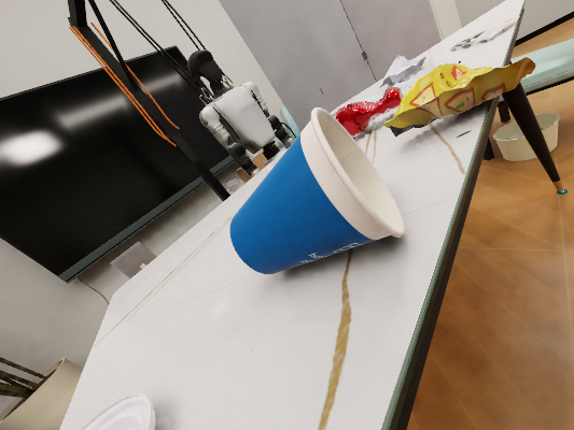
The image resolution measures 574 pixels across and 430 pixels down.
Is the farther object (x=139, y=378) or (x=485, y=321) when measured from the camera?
(x=485, y=321)

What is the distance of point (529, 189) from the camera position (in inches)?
35.54

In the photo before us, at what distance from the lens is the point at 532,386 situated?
0.496m

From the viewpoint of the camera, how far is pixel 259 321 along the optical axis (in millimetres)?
144

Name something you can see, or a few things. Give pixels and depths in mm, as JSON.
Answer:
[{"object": "blue paper cup", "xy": [290, 221], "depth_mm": 115}, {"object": "crumpled white paper", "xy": [400, 72], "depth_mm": 556}, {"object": "crumpled yellow wrapper", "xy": [449, 95], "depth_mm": 172}]

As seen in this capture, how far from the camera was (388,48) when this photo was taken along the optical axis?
1.240m

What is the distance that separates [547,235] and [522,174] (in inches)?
17.47

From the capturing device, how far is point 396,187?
0.168 m

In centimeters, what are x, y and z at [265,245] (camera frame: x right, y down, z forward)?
(-1.2, 1.9, 13.3)

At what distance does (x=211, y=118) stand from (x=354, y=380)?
3.505ft

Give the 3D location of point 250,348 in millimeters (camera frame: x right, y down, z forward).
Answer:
(-21, 80, 129)

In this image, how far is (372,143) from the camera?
0.298 m

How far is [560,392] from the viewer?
0.462 m

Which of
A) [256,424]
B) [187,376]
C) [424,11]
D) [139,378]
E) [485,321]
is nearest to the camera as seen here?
[256,424]

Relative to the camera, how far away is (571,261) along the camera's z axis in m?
0.624

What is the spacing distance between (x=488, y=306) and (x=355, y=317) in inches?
35.80

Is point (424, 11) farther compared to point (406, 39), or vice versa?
point (406, 39)

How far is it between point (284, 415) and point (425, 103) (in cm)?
23.9
